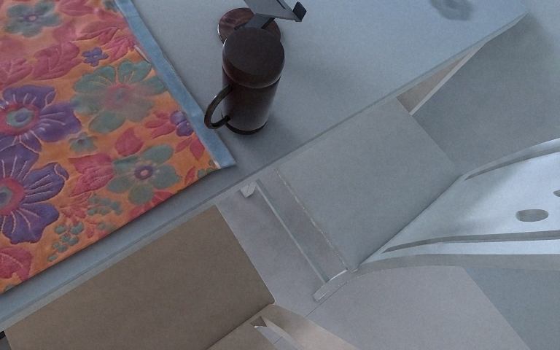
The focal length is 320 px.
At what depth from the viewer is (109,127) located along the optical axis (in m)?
0.398

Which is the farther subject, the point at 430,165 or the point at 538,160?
the point at 430,165

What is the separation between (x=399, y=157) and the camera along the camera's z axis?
2.743 ft

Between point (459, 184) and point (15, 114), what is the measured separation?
845 millimetres

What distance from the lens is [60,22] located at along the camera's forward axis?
44.0 cm

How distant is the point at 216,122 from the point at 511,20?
25.32 inches

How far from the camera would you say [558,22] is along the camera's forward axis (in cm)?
65.9

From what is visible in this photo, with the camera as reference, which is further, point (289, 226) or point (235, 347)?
point (289, 226)

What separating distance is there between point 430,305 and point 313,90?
3.403 ft

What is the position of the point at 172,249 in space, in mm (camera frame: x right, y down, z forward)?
(-216, 149, 652)

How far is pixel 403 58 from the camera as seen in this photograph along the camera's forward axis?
1.799 feet

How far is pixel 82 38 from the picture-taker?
0.436 m

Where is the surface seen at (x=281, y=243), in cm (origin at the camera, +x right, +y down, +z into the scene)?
(0.4, 24.4, 115.8)

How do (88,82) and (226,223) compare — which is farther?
(226,223)

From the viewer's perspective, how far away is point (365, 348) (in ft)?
3.535

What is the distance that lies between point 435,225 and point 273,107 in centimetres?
39.1

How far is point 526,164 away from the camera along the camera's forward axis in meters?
0.614
